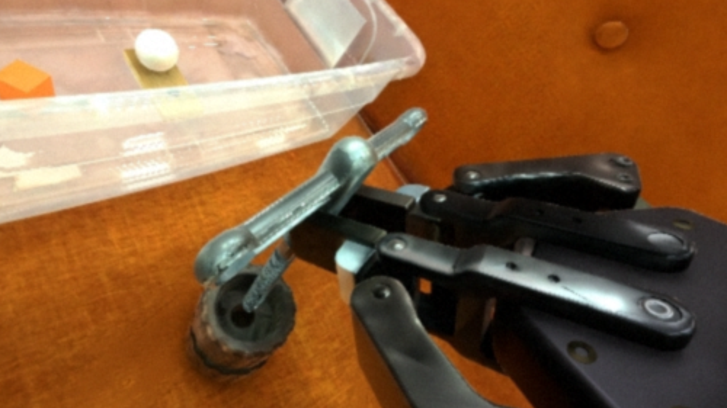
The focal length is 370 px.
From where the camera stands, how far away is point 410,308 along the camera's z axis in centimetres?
8.7

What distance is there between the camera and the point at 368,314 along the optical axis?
0.086 metres

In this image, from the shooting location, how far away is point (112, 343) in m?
0.222

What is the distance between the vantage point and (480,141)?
389 millimetres

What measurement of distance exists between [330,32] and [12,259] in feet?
1.128

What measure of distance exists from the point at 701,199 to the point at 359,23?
326mm

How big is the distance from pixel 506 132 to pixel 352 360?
25.7cm

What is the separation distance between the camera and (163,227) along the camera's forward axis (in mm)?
277

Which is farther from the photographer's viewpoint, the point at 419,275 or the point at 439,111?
the point at 439,111

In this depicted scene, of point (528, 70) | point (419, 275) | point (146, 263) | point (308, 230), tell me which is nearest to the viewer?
point (419, 275)

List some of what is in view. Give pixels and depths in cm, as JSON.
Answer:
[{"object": "white ball", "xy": [156, 50], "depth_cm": 31.1}, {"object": "black hollow cylinder", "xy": [229, 375], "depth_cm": 22.0}]

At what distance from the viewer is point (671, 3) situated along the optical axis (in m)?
0.330

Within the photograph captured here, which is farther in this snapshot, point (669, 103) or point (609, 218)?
point (669, 103)

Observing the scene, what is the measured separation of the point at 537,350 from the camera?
82 mm

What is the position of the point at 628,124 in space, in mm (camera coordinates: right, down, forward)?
(219, -67, 333)

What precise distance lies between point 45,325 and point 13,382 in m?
0.032

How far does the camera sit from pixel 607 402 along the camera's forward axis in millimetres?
70

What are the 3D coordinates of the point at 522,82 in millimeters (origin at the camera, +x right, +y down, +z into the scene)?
(147, -115, 366)
